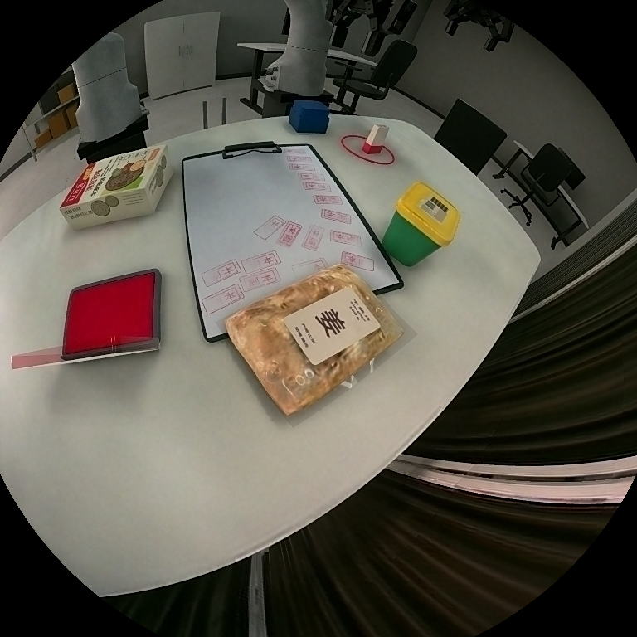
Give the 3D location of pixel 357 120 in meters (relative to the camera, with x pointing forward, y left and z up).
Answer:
(0.475, -0.098, 0.504)

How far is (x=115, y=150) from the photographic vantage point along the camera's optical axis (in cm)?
30.2

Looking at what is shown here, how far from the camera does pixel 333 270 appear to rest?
0.766ft

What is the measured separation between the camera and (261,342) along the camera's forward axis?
0.608ft

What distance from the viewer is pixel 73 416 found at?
0.137 meters

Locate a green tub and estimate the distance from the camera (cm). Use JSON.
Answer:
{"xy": [396, 237], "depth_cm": 26.0}

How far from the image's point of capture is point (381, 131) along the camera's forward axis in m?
0.352

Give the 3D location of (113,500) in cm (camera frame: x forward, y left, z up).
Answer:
(12.0, 18.7, -16.5)

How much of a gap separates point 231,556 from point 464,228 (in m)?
0.558

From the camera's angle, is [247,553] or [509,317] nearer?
[247,553]

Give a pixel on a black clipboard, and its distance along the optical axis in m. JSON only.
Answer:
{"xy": [401, 283], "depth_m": 0.273}

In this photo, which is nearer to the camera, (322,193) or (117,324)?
(117,324)

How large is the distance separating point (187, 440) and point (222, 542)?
0.325 feet

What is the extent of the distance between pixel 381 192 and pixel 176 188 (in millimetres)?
308

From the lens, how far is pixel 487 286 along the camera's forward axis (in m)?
0.323

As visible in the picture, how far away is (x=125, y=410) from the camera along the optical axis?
0.159 meters

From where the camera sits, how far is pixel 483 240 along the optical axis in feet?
1.231

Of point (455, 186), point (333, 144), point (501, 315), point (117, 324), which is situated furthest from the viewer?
point (455, 186)

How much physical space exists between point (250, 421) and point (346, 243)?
0.704ft
